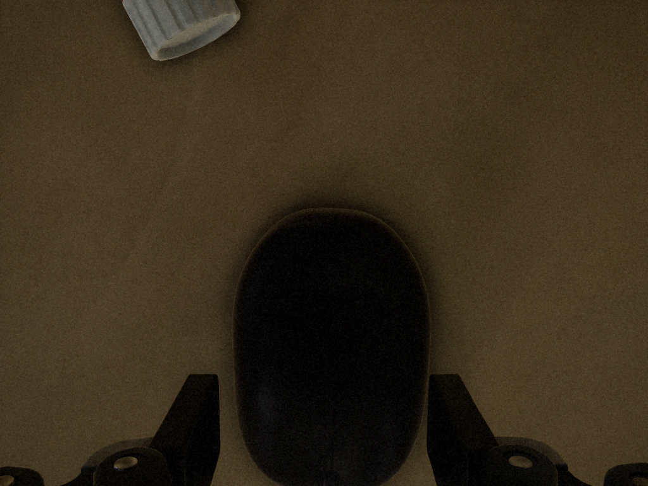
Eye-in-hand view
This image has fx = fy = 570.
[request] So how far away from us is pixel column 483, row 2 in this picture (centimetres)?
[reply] 17.8 centimetres.
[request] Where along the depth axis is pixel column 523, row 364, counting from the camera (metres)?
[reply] 0.200 metres.
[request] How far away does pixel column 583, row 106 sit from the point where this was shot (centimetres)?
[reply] 18.5 centimetres.
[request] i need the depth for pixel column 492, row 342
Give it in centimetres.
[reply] 19.9 centimetres.
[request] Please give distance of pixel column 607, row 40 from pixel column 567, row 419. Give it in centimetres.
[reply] 13.0 centimetres.
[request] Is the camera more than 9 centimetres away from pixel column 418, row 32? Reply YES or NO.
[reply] YES.
